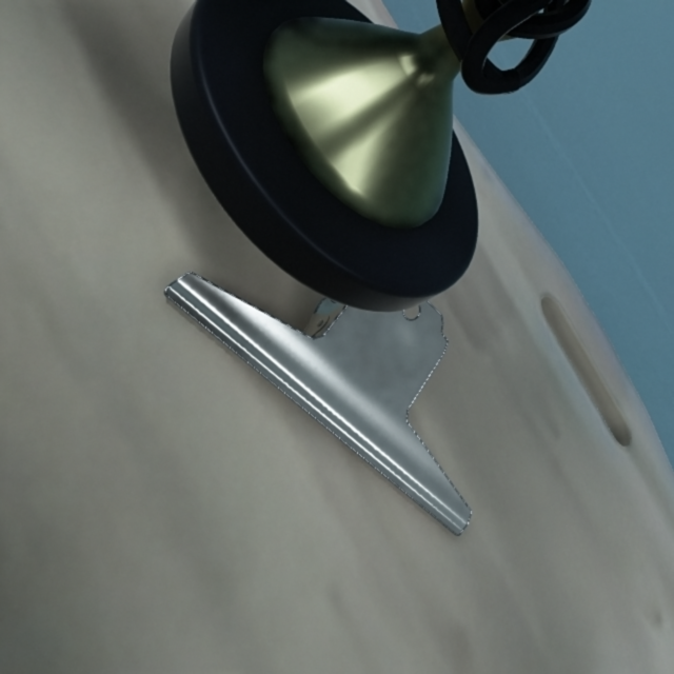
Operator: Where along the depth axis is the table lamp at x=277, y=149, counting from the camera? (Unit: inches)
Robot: 8.2 inches
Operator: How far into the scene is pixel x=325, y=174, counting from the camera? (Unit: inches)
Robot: 8.5 inches
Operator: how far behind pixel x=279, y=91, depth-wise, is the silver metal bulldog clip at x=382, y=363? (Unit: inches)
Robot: 4.0 inches
